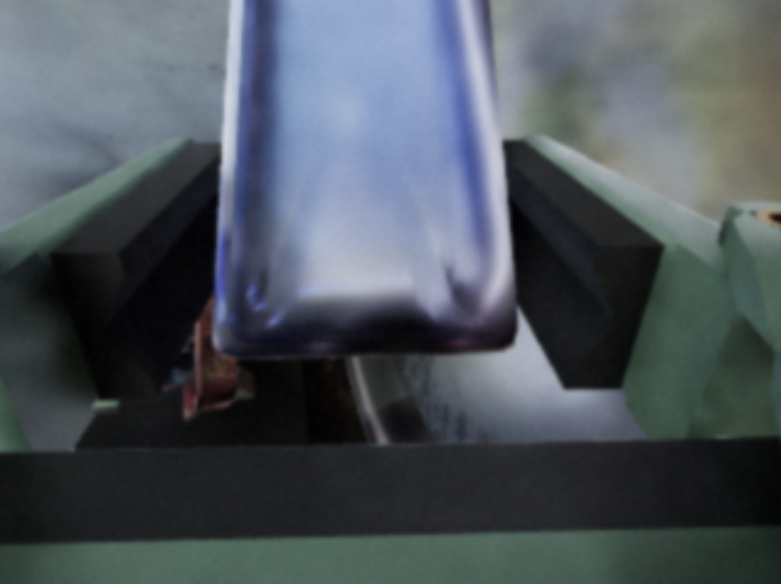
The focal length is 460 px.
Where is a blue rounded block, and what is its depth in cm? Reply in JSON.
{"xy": [348, 144], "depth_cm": 9.1}
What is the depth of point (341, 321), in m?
0.081
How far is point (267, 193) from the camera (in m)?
0.088
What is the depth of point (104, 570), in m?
0.020
